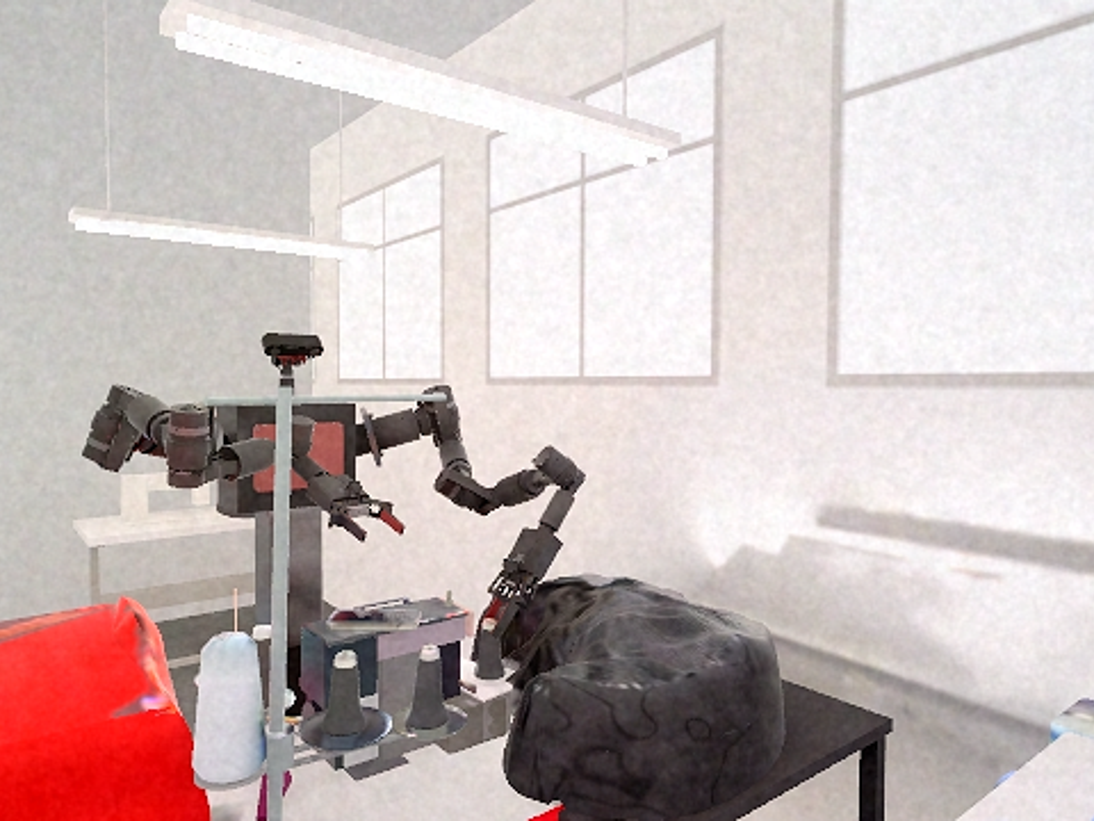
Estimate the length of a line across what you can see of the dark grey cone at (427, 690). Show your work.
Actual size ≈ 12.1 cm
Edge pixels: (427, 645), (427, 729)
Apparent size = 729 - 645 = 84 px
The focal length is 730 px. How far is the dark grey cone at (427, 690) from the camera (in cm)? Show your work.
Depth = focal length · actual size / apparent size = 730 · 12.1 / 84 = 105.2 cm
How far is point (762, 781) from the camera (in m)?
1.283
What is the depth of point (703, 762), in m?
1.198
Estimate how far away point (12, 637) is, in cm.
105.9
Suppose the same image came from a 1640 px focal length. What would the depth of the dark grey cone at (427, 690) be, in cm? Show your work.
Depth = focal length · actual size / apparent size = 1640 · 12.1 / 84 = 236.2 cm
